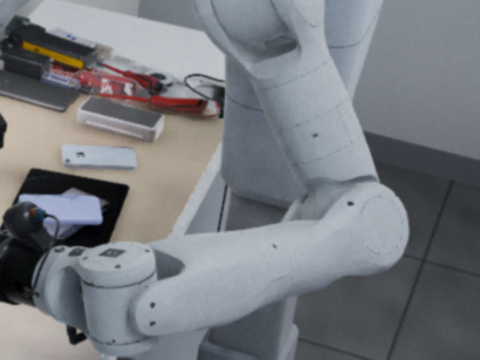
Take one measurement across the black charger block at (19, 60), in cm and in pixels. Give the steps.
Physical span ≈ 8.7 cm
Edges: (0, 55), (49, 69)
Span in pixels = sqrt((49 - 0)^2 + (69 - 55)^2) = 51 px
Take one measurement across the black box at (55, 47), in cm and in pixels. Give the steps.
Physical span ≈ 15.6 cm
Edges: (9, 32), (95, 61)
Span in pixels = sqrt((95 - 9)^2 + (61 - 32)^2) = 91 px
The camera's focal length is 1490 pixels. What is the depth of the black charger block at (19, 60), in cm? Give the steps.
Depth = focal length * physical span / span in pixels = 1490 * 8.7 / 51 = 254.2 cm
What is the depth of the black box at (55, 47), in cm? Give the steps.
Depth = focal length * physical span / span in pixels = 1490 * 15.6 / 91 = 255.4 cm
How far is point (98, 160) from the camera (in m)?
2.25
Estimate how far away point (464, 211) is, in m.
3.73
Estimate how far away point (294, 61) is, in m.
1.62
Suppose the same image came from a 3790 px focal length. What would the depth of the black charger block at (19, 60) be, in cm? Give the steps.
Depth = focal length * physical span / span in pixels = 3790 * 8.7 / 51 = 646.5 cm
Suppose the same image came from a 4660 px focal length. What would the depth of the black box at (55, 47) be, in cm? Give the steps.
Depth = focal length * physical span / span in pixels = 4660 * 15.6 / 91 = 798.9 cm
